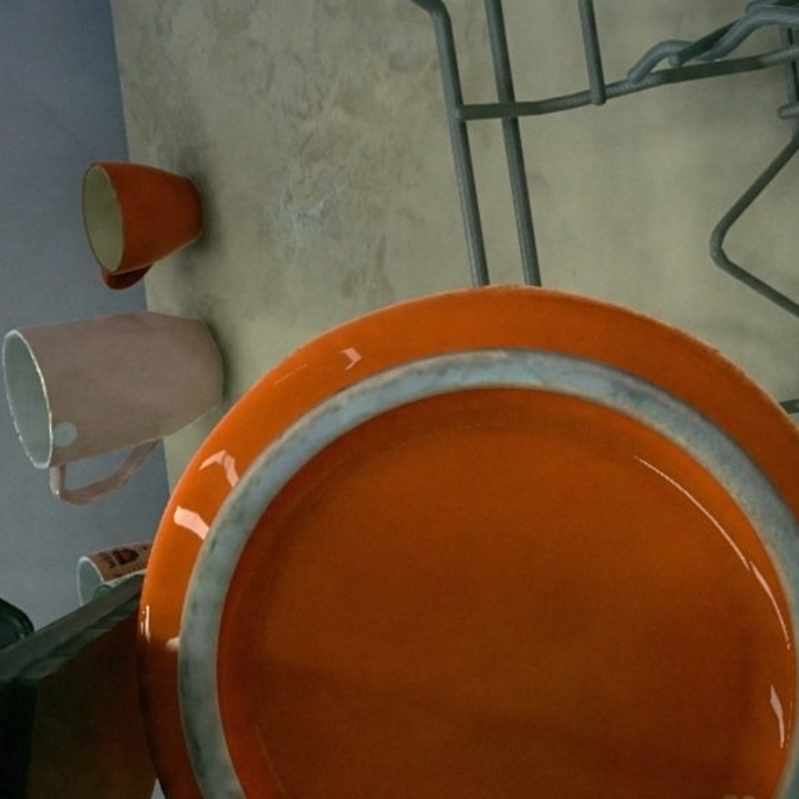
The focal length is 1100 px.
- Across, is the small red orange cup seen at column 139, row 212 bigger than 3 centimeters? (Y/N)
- Y
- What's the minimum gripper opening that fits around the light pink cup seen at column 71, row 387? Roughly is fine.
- 13 centimeters
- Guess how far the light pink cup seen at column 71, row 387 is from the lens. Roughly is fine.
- 61 centimeters
